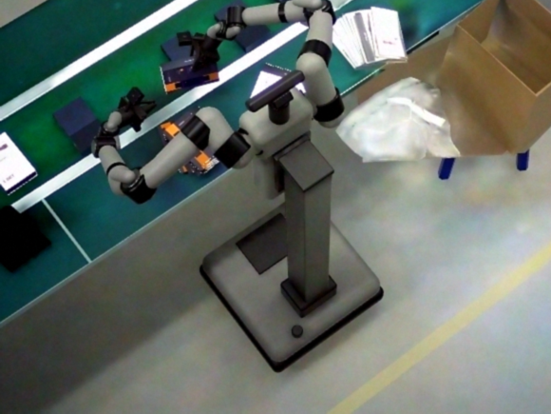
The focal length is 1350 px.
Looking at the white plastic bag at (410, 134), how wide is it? 36 cm.
